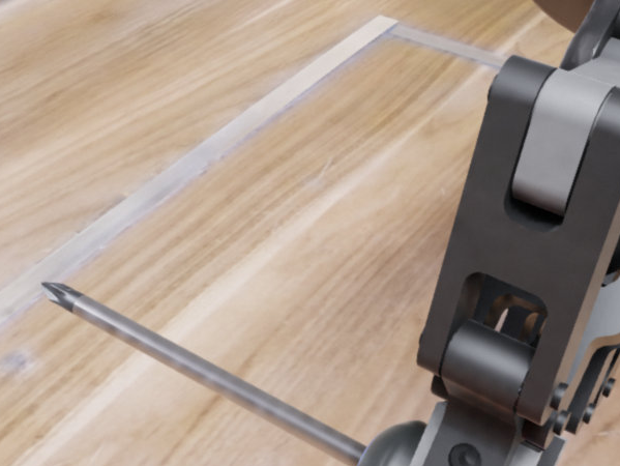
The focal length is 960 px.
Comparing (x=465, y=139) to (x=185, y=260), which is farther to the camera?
(x=465, y=139)

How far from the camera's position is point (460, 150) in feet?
1.991

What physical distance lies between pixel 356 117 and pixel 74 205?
19.8 centimetres

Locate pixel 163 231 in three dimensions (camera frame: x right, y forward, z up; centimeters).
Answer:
(-8.0, 52.3, 0.1)

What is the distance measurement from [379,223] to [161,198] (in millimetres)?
124

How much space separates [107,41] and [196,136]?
0.144 meters

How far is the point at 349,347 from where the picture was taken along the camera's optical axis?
46.0 cm

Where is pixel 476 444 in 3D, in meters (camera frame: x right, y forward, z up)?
(0.032, 0.184, -0.040)

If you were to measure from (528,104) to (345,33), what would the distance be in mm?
595

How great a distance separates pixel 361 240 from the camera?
1.730 feet

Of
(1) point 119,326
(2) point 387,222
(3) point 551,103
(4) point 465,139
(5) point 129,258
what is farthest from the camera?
(4) point 465,139

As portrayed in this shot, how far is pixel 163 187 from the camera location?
0.556 m

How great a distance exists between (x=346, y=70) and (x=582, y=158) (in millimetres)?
544

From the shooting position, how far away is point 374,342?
0.464 metres

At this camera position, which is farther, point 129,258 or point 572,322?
point 129,258

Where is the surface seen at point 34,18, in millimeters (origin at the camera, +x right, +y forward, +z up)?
(-207, 721, 161)

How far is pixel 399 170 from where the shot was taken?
0.585 meters

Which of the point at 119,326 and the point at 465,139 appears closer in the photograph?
the point at 119,326

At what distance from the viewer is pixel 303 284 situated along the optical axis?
49.5 centimetres

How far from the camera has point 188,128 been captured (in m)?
0.609

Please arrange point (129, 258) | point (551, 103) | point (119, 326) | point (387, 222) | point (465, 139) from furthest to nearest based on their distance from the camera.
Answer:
point (465, 139) → point (387, 222) → point (129, 258) → point (119, 326) → point (551, 103)

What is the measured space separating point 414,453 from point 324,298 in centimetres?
28.3

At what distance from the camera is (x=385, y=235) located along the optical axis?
0.532m
